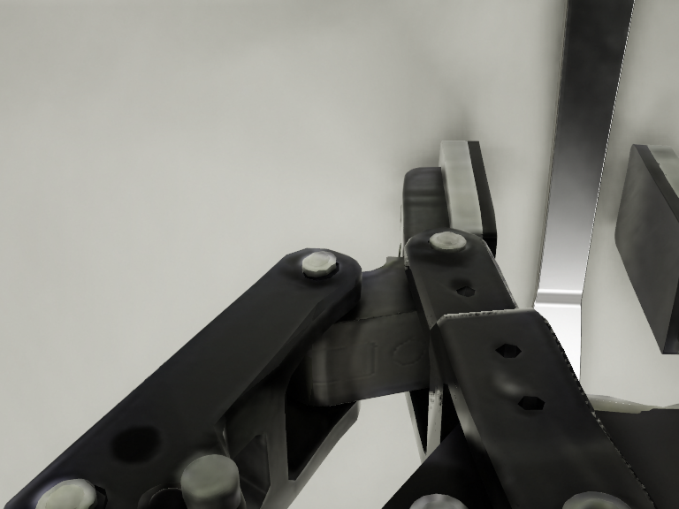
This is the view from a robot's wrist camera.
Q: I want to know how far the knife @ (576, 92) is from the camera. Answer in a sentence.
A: The camera is separated from the knife @ (576, 92) by 15.5 centimetres.
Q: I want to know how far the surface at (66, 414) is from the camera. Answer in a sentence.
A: The camera is separated from the surface at (66, 414) by 20.4 centimetres.
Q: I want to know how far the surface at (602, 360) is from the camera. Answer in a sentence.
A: The camera is separated from the surface at (602, 360) by 18.6 centimetres.
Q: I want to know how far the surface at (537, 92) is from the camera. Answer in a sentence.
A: The camera is separated from the surface at (537, 92) by 15.9 centimetres.
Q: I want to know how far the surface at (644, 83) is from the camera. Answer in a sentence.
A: The camera is separated from the surface at (644, 83) by 15.7 centimetres.
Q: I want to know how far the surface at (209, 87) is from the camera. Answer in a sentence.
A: The camera is separated from the surface at (209, 87) by 16.3 centimetres.
